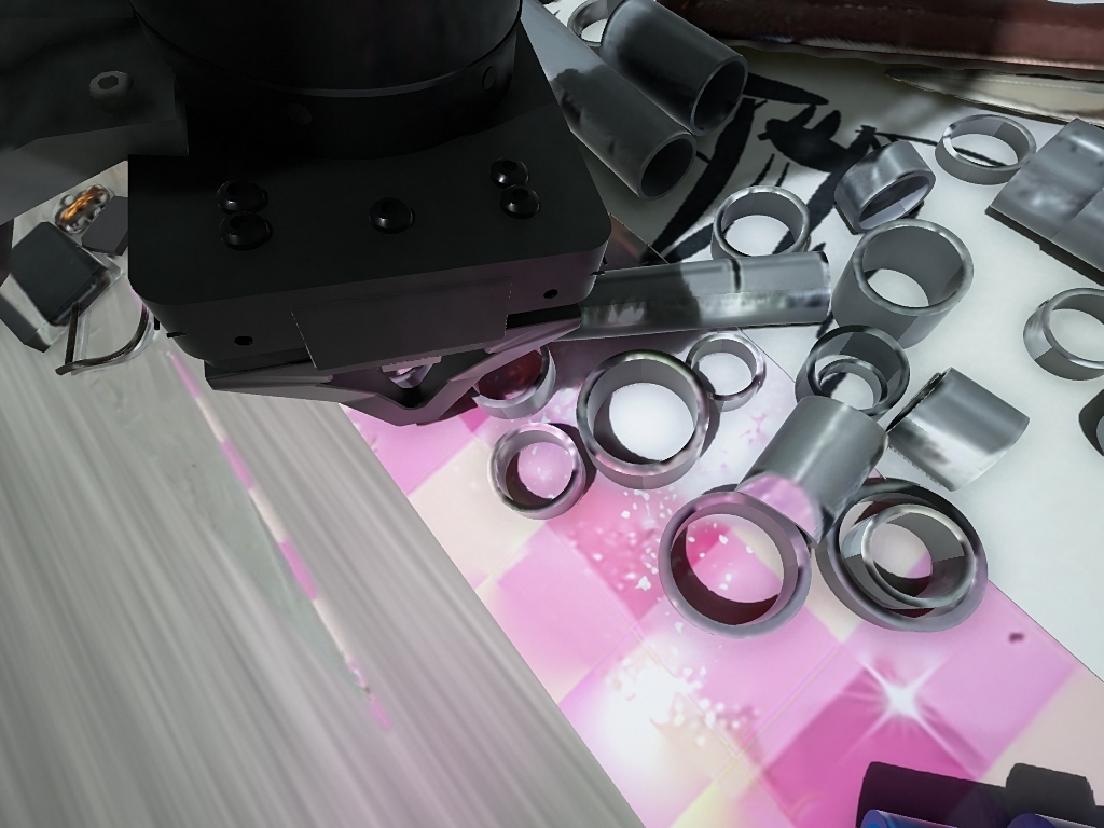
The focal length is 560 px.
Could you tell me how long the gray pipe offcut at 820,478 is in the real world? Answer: 3.2 centimeters
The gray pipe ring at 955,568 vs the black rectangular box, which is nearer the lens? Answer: The gray pipe ring
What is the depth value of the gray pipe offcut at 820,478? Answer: 12.9 centimeters
